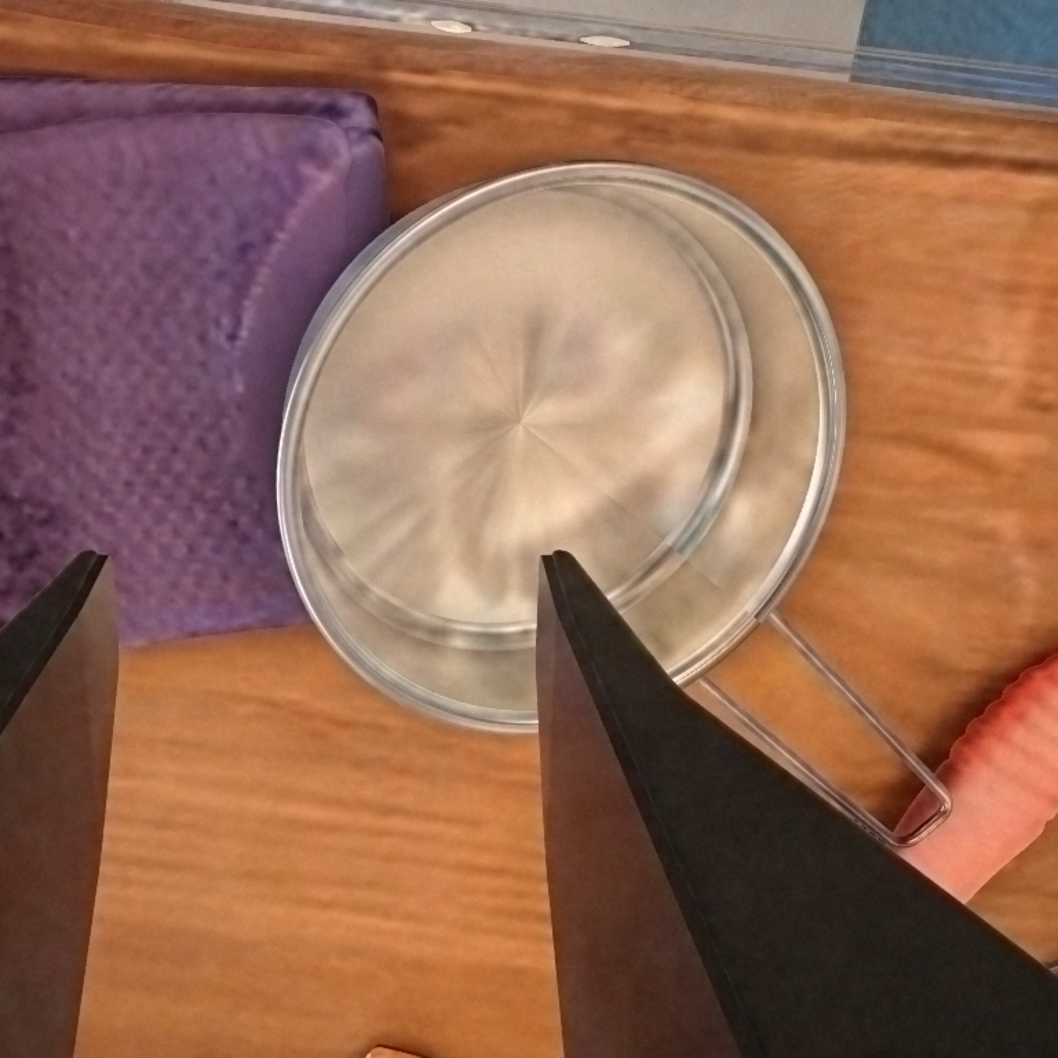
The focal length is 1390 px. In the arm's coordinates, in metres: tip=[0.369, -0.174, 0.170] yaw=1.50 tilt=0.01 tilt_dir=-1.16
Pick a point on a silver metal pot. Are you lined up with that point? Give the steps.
Silver metal pot: pixel (502, 379)
Where the gripper would land: (361, 329)
Error right in the picture ≈ 0.025 m
Error up in the picture ≈ -0.010 m
Picture right, in the arm's axes = (cos(yaw), sin(yaw)) = (cos(1.50), sin(1.50)) = (0.071, 0.997)
Picture up, in the arm's axes = (-sin(yaw), cos(yaw)) = (-0.997, 0.071)
Move = error right × picture right + error up × picture up = 0.025 × (0.071, 0.997) + (-0.010) × (-0.997, 0.071) = (0.012, 0.024) m
New position = tip + move = (0.369, -0.174) + (0.012, 0.024) = (0.381, -0.150) m
Length of the move = √(0.012² + 0.024²) = 0.027 m
Lined up (within 0.02 m)? 0.027 ≥ 0.02, so no
